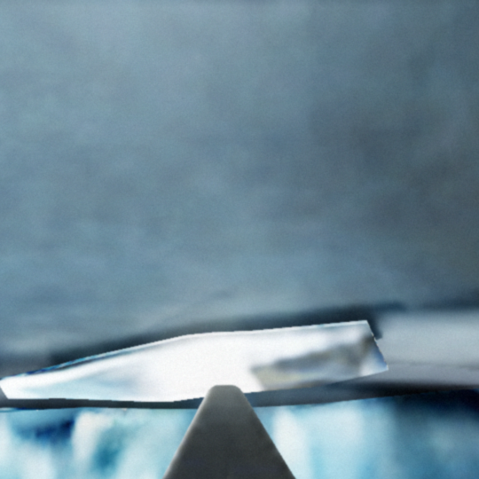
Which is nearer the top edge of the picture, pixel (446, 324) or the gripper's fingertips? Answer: pixel (446, 324)
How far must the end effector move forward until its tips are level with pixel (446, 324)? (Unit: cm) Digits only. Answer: 0.8
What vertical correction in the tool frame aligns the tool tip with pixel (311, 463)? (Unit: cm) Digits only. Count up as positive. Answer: -1.6
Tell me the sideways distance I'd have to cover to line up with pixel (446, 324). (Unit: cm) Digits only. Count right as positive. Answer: +3.5
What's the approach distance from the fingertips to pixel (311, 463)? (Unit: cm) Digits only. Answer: 0.6
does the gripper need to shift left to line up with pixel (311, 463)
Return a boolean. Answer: false
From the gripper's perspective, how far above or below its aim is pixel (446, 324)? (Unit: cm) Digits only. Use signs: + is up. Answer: +1.2
